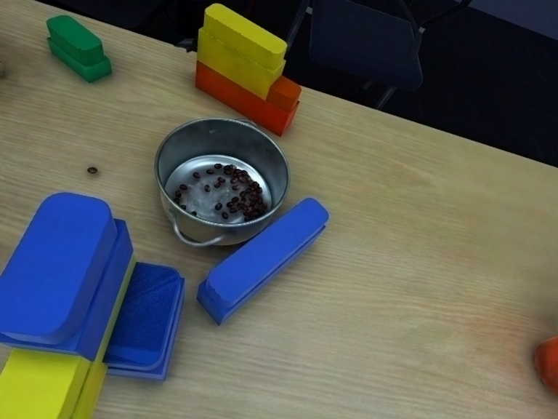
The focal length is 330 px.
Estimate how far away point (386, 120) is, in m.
0.49
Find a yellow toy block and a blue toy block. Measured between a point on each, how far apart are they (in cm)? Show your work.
Yellow toy block: pixel (227, 41), depth: about 35.3 cm
Blue toy block: pixel (78, 292), depth: about 13.1 cm
Gap in the image plane: about 21.2 cm
Depth gap = 35.3 - 13.1 = 22.2 cm
Total distance = sqrt(gap in the image plane^2 + depth gap^2) = sqrt(21.2^2 + 22.2^2) = 30.7 cm
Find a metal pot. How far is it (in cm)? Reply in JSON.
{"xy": [206, 139], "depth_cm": 34.5}
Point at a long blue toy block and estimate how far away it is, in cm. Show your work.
Position in the image: (268, 260)
Edges: (204, 307), (321, 204)
Span in the image = sqrt((321 - 204)^2 + (307 - 204)^2) = 156 px
Physical span: about 13.3 cm
Depth = focal length * physical span / span in the image = 330 * 13.3 / 156 = 28.1 cm
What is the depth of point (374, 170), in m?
0.43
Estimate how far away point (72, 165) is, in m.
0.32
